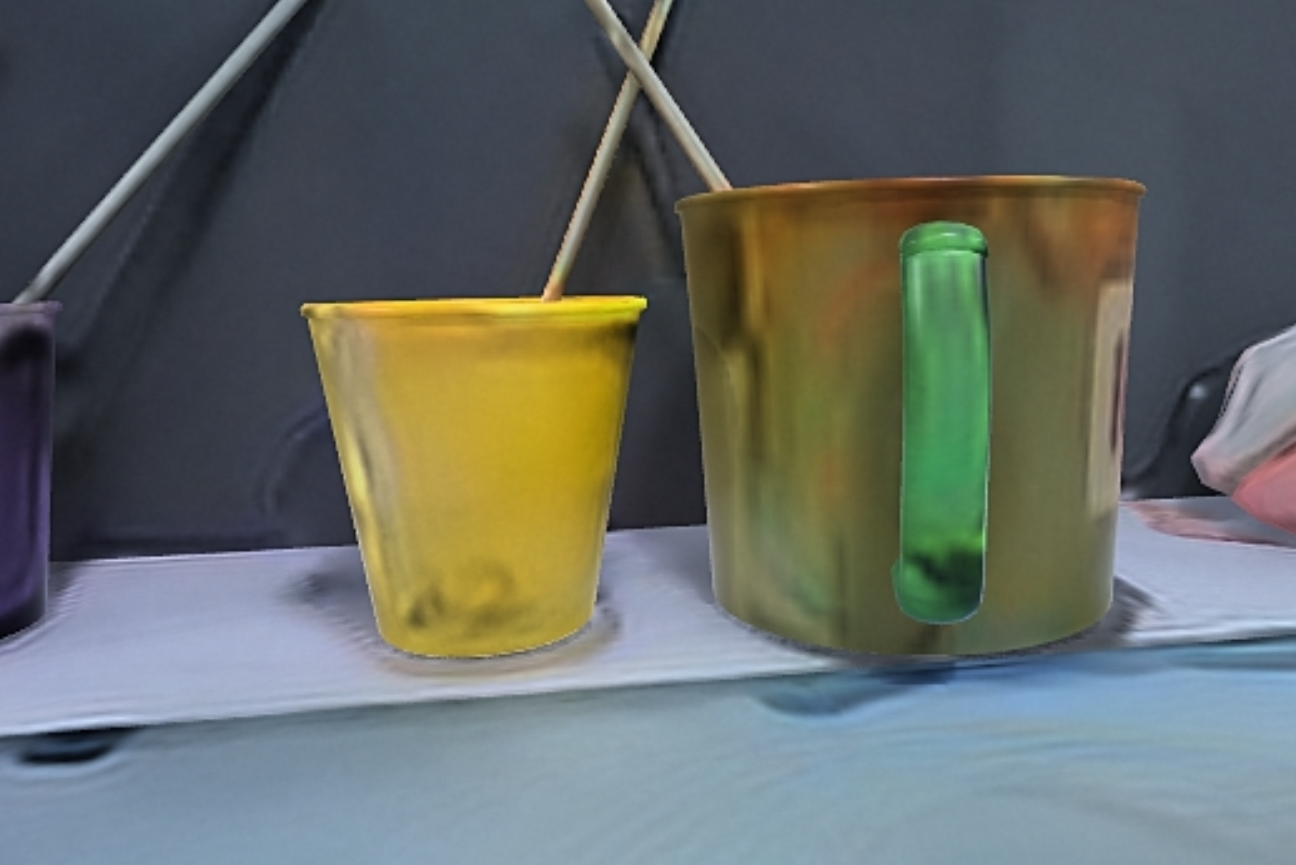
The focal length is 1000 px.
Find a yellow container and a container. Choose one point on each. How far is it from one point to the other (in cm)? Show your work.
Yellow container: pixel (502, 457), depth ~ 17.6 cm
Container: pixel (858, 382), depth ~ 17.6 cm
Gap in the image plane ~ 6.4 cm
Depth gap = 17.6 - 17.6 = 0.0 cm
Distance = sqrt(gap in the image plane**2 + depth gap**2) = sqrt(6.4**2 + 0.0**2) = 6.4 cm
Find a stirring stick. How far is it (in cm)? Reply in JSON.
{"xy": [567, 259], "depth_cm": 22.9}
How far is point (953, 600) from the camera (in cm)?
15.9
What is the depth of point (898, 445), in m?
0.175
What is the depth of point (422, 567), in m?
0.179
